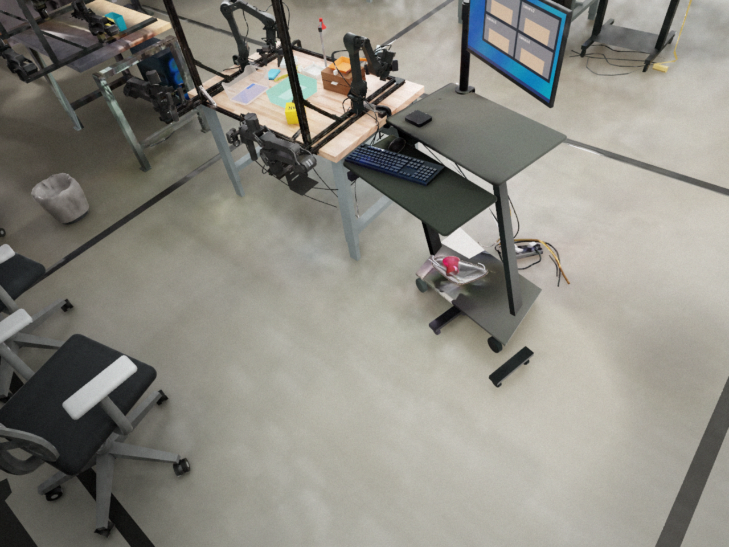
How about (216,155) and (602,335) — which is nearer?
(602,335)

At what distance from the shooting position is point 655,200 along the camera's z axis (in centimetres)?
319.8

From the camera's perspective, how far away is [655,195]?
323.0 cm

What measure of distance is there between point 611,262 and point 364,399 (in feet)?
5.409

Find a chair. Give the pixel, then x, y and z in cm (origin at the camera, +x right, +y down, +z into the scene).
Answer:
(148, 369), at (-90.5, 40.3, 209.3)

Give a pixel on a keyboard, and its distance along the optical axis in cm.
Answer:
[411,170], 222.6 cm

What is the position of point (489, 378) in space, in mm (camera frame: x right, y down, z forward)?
(612, 515, 2440)

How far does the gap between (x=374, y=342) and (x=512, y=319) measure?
73.8 cm

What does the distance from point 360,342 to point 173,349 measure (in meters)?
1.066

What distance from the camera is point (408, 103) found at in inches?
108.04

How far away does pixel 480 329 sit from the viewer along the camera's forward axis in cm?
270.3

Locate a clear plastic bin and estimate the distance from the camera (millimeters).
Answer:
(252, 76), 2988 millimeters

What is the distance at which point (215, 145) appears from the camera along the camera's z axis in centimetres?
412.1

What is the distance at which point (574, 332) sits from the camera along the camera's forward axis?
8.638 ft

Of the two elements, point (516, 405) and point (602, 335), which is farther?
point (602, 335)

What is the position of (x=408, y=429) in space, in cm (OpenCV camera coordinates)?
(20.8, 74.7, 238.1)

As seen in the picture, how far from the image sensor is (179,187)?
12.477 feet

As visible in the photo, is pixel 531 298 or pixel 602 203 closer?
pixel 531 298

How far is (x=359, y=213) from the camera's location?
3405 mm

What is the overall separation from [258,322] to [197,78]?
143.5 cm
